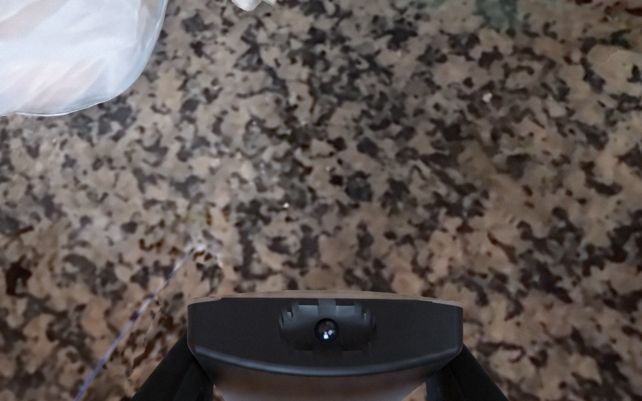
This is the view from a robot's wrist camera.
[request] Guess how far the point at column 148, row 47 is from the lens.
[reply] 38 cm.
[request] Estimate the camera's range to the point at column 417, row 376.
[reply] 12 cm.
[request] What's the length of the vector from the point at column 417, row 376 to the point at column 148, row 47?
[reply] 31 cm.
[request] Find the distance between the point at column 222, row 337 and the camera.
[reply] 10 cm.
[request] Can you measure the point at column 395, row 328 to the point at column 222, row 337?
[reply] 3 cm.
